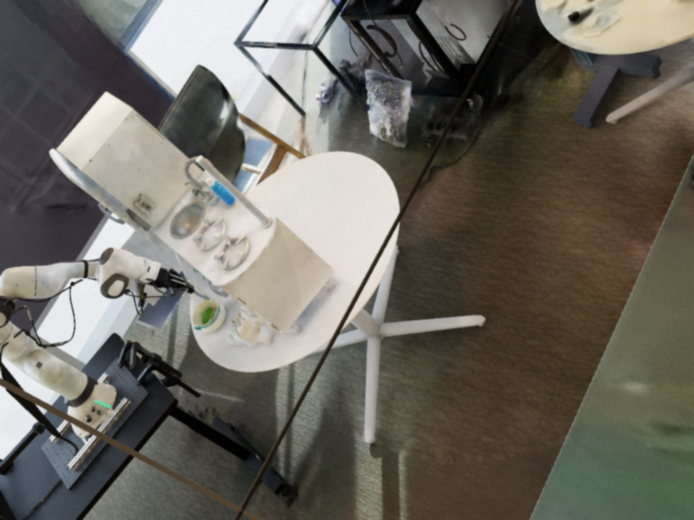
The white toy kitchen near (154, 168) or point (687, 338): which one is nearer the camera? Point (687, 338)
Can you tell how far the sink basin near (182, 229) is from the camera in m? Around 3.45 m
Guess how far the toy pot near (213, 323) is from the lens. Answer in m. Around 3.67 m
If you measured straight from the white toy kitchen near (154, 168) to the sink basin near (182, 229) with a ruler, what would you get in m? Around 0.25 m
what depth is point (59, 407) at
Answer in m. Around 3.83 m
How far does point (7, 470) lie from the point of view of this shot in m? Around 3.78 m
